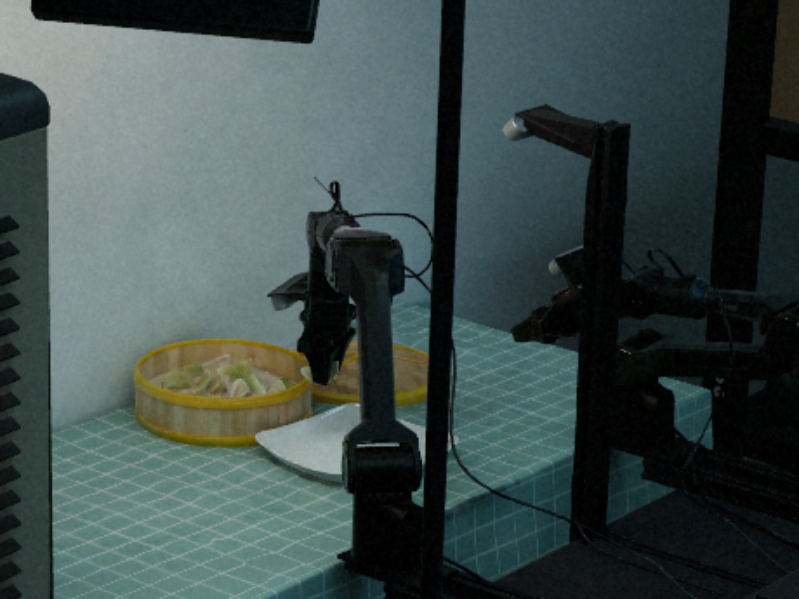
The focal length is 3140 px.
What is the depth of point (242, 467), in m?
4.41
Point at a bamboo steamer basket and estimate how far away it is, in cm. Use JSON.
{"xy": [179, 415], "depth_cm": 448.2}
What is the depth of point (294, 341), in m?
4.92
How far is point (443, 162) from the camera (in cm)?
320.8
